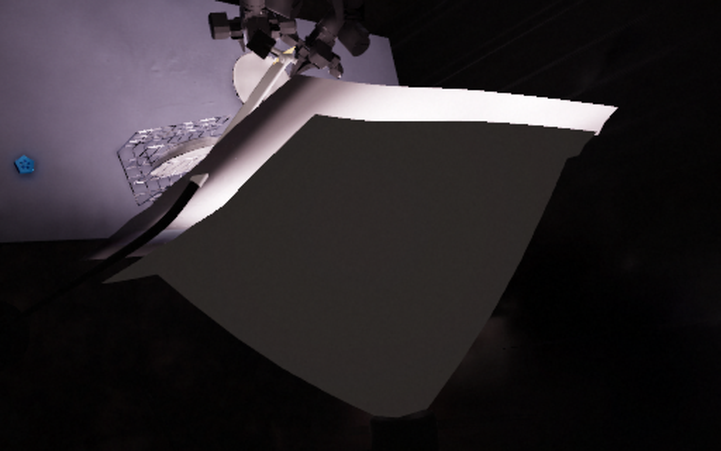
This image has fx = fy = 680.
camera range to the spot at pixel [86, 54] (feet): 4.7
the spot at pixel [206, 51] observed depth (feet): 5.4
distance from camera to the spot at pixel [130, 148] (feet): 4.7
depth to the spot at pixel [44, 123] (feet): 4.4
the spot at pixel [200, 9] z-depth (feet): 5.4
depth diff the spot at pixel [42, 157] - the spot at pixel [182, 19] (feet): -1.0
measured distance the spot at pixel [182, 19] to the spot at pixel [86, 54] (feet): 0.9
